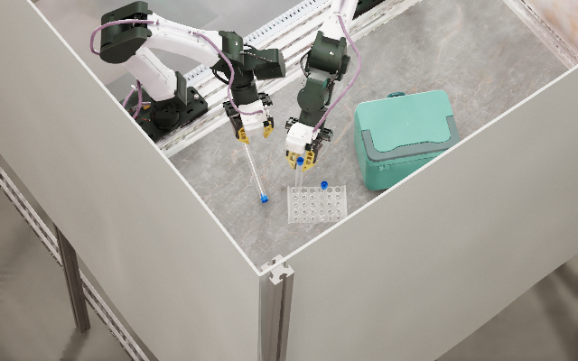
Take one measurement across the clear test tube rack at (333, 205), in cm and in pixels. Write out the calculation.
Actual span ≈ 13.0 cm
Opposite edges: (288, 205), (346, 203)
Span in the image = √((346 - 288)² + (205 - 203)²) = 58 px
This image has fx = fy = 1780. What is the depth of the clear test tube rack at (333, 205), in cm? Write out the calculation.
Depth = focal length · actual span / span in the image = 1780 · 13.0 / 58 = 399.0 cm
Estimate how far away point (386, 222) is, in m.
3.06
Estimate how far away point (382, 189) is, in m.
4.01
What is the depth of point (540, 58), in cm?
418.7
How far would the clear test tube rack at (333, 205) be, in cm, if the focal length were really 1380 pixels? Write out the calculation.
Depth = focal length · actual span / span in the image = 1380 · 13.0 / 58 = 309.3 cm
